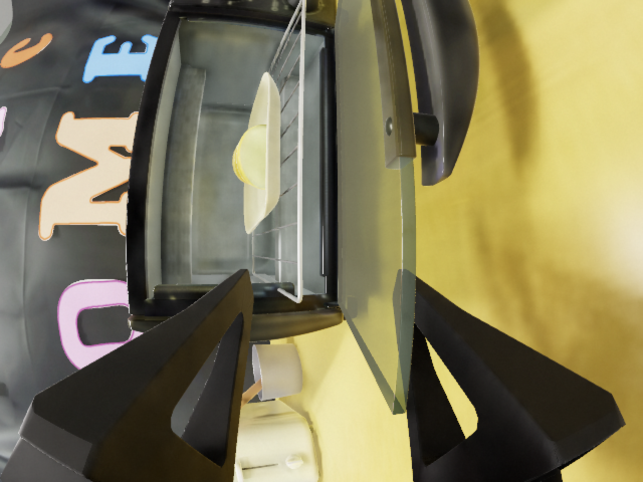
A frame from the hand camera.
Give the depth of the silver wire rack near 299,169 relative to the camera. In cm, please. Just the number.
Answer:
17.8
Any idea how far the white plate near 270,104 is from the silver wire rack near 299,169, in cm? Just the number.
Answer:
6.6
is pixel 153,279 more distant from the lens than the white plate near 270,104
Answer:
yes
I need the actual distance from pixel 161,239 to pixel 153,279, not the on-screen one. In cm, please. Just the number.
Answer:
5.8
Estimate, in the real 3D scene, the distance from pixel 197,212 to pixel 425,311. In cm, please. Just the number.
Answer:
40.5
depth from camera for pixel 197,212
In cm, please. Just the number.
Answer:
40.6
